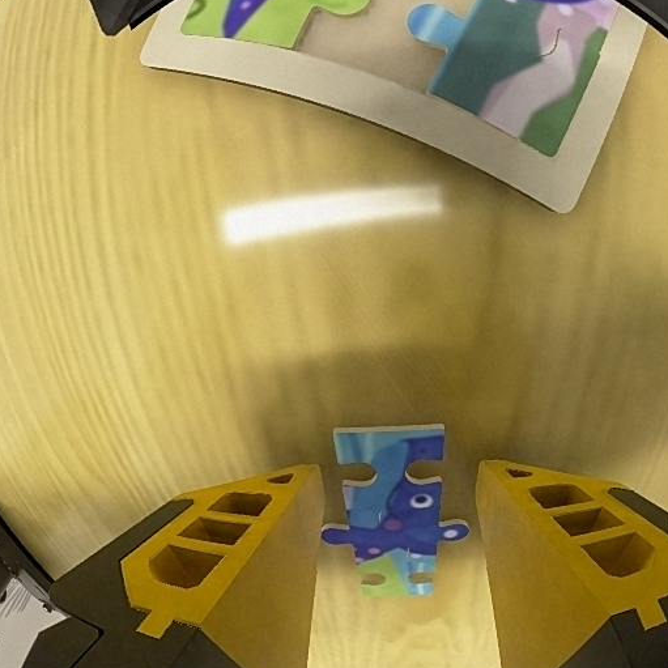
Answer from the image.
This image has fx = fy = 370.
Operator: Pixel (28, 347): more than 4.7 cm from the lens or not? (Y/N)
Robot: Y
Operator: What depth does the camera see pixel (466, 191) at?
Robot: 6.6 cm
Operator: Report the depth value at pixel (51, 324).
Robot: 9.4 cm
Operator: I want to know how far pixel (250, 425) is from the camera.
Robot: 9.5 cm
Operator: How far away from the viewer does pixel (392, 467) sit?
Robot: 9.1 cm
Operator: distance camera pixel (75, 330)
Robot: 9.3 cm
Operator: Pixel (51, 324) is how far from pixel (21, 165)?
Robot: 5.1 cm
